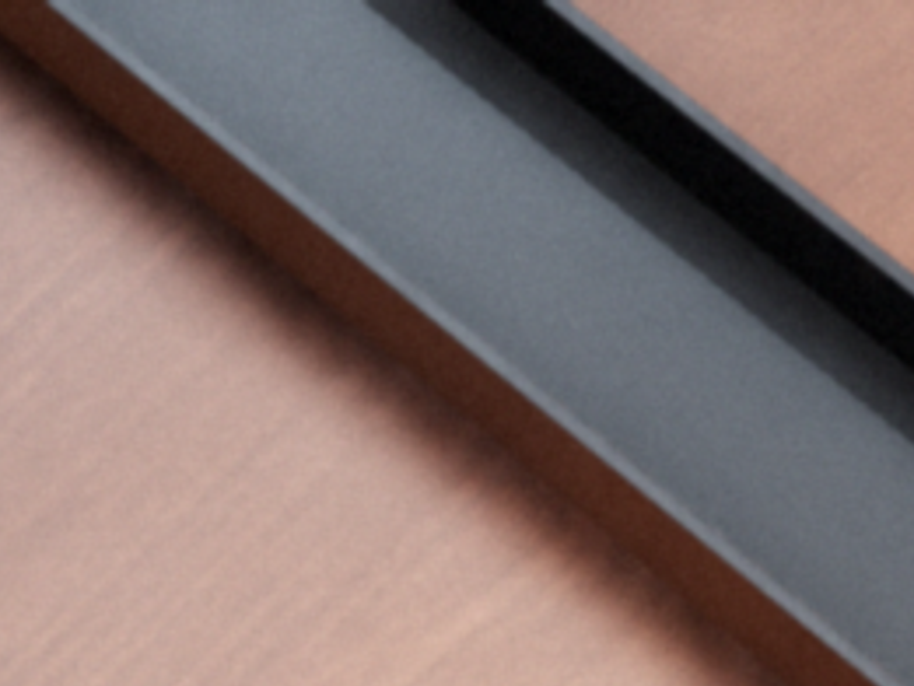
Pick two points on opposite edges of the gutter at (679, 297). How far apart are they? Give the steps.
Physical span ≈ 6.0 cm
Edge pixels: (536, 472), (784, 171)
Apparent span = √((784 - 536)² + (472 - 171)²) = 390 px
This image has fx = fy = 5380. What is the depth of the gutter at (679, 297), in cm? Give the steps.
Depth = focal length · physical span / apparent span = 5380 · 6.0 / 390 = 82.8 cm
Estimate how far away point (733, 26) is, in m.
0.883
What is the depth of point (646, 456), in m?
0.843
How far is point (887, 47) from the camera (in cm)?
88.1
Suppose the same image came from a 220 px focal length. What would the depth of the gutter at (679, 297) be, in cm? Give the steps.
Depth = focal length · physical span / apparent span = 220 · 6.0 / 390 = 3.4 cm
